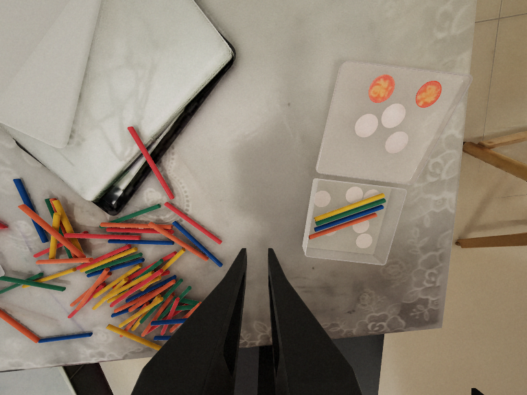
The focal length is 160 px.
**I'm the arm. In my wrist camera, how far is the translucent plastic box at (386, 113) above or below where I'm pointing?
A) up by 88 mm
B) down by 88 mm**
A

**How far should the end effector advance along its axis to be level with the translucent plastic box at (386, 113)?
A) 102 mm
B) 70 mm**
B

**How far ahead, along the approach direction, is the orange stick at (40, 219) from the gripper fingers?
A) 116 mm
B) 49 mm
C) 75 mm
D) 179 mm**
B

